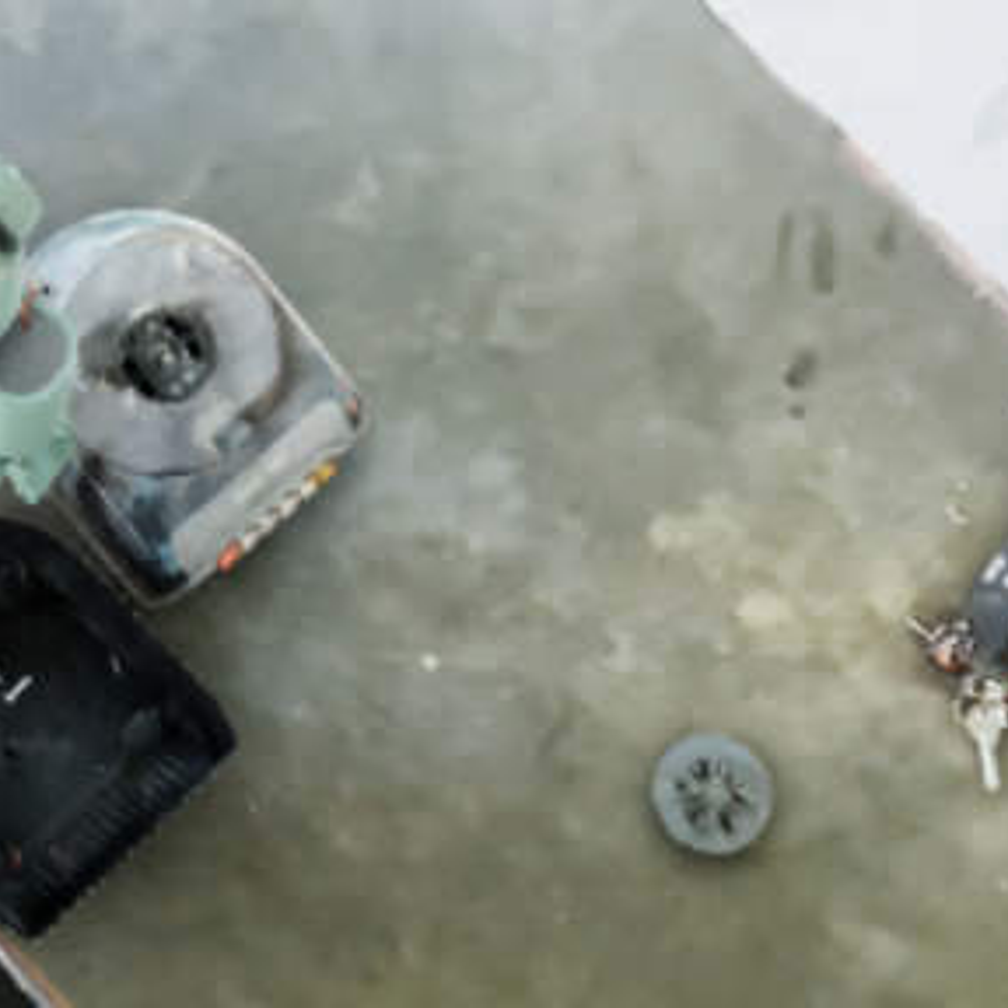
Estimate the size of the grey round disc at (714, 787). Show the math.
Real span: about 5.8 cm
Opposite edges: (714, 735), (714, 853)
Apparent span = 853 - 735 = 118 px
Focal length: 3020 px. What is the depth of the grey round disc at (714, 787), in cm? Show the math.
Distance = focal length * real span / apparent span = 3020 * 5.8 / 118 = 148.4 cm
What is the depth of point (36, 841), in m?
1.439
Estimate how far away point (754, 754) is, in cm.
147.2
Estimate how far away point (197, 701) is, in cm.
142.7
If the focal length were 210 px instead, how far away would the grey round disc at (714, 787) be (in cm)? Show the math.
Distance = focal length * real span / apparent span = 210 * 5.8 / 118 = 10.3 cm
